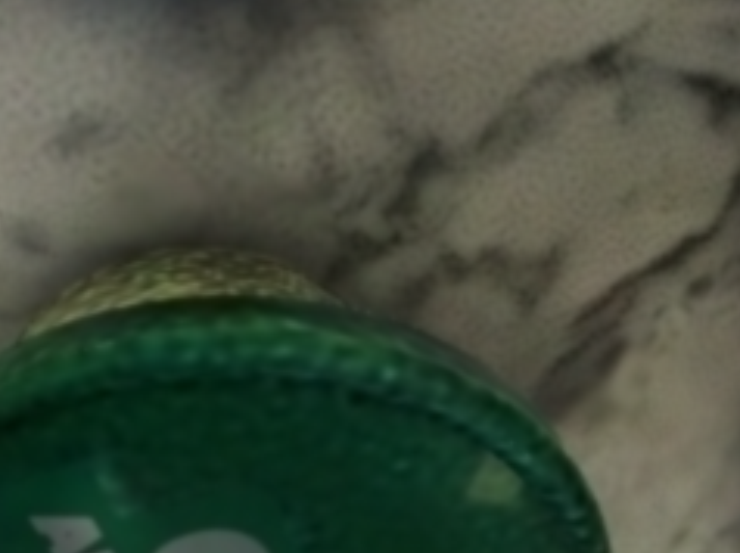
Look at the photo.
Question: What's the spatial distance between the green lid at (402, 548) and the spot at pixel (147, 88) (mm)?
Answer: Approximately 88 millimetres.

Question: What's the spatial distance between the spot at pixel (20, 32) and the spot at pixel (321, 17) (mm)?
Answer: Approximately 51 millimetres.

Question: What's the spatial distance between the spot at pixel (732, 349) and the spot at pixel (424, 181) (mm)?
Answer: Approximately 89 millimetres.

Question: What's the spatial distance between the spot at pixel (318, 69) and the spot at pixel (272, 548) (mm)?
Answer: Approximately 86 millimetres.

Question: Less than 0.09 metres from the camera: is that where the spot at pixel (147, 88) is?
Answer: no

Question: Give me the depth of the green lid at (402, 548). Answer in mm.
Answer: It's roughly 64 millimetres from the lens.

